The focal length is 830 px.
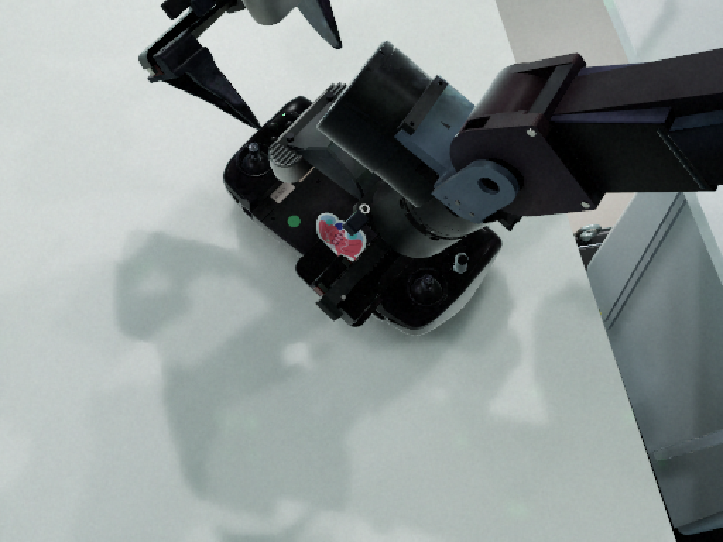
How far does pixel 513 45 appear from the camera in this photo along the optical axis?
1636 millimetres

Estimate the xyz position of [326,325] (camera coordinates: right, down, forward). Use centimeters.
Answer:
(-2.7, 4.2, 64.7)

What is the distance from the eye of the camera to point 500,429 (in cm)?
61.6

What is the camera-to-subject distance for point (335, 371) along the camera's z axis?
63.1 cm

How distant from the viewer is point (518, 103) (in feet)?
1.28

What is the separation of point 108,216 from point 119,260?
0.04 meters

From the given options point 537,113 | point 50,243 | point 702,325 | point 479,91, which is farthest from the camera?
point 702,325

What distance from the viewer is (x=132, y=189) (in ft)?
2.27

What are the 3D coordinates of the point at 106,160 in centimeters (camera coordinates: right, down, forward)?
(-21.6, -9.4, 70.3)

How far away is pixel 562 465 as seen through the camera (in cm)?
60.7

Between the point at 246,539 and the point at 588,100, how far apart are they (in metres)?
0.39

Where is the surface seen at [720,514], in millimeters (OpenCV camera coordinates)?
(427, 289, 987)

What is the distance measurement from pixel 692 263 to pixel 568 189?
629 millimetres

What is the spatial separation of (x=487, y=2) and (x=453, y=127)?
1.297 ft

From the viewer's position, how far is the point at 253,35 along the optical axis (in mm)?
764

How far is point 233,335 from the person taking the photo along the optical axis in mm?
641

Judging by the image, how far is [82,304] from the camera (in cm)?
64.8

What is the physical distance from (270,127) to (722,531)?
877mm

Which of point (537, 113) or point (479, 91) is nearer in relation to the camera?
point (537, 113)

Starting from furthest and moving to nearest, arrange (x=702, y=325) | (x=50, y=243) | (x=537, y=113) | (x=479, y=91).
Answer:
1. (x=702, y=325)
2. (x=479, y=91)
3. (x=50, y=243)
4. (x=537, y=113)

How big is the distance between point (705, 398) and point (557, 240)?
41.6 centimetres

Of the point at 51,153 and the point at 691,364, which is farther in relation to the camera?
the point at 691,364

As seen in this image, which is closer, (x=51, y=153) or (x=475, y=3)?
(x=51, y=153)
